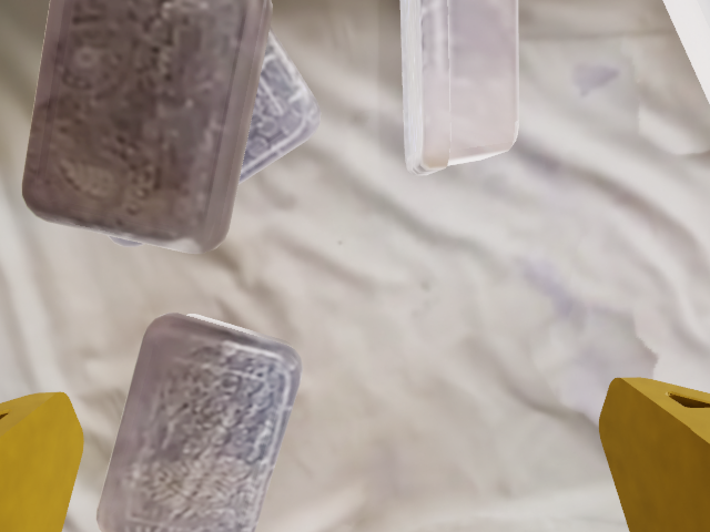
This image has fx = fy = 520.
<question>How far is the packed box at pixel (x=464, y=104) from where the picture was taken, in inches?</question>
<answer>10 inches</answer>
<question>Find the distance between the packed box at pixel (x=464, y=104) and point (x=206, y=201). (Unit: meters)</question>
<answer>0.13 meters</answer>
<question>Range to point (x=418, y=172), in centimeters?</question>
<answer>29 centimeters</answer>
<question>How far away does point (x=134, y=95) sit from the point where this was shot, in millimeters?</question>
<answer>223 millimeters</answer>
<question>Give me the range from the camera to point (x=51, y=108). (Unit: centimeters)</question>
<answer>22 centimeters</answer>
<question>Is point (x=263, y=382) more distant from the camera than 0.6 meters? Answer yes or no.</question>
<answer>no</answer>
